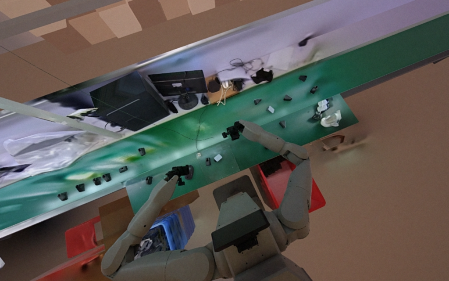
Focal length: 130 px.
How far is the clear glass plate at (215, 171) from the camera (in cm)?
111.4
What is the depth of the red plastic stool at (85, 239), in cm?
135.3
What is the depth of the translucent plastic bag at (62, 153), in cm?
114.5
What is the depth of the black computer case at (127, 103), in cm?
101.2
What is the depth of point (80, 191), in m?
1.15
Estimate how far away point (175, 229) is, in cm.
127.4
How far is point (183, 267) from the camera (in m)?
0.53
